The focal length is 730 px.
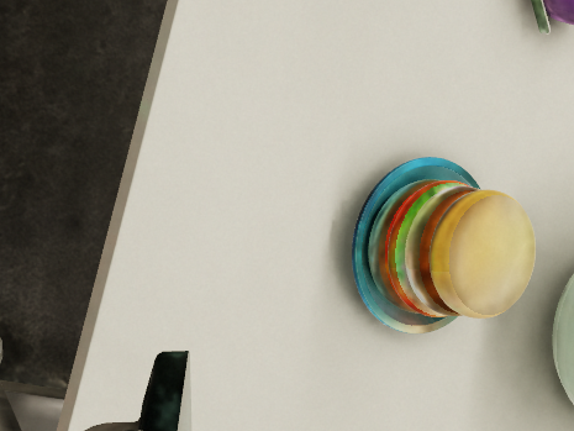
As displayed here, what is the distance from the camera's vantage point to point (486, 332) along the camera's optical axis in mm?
455

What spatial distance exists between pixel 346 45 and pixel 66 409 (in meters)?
0.238

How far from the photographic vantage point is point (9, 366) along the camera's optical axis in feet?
3.495

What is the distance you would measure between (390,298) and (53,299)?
0.815 metres

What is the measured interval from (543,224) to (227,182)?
221 mm

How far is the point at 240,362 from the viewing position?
1.229 ft

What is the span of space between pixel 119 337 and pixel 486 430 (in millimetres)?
245

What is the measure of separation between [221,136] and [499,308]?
0.161 m

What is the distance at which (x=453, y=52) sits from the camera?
43.5 centimetres

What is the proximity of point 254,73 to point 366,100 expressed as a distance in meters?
0.069

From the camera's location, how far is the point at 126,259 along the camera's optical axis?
344 mm

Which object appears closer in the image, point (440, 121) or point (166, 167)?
point (166, 167)

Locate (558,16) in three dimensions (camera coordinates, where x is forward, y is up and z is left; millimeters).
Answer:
(451, 119, -163)

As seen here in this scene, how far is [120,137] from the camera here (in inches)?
44.70

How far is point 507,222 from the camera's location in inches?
14.43

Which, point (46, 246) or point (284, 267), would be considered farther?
point (46, 246)

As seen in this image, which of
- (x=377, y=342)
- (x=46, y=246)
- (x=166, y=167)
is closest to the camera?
(x=166, y=167)

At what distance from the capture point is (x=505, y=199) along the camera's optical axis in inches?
14.46

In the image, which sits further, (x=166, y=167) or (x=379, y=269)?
(x=379, y=269)

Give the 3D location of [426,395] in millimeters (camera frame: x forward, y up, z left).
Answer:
(434, -106, -82)

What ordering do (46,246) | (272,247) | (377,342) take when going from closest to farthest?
(272,247) < (377,342) < (46,246)

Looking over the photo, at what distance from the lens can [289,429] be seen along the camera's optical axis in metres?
0.390

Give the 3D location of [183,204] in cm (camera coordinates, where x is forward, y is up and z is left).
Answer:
(35.7, 0.5, 5.1)
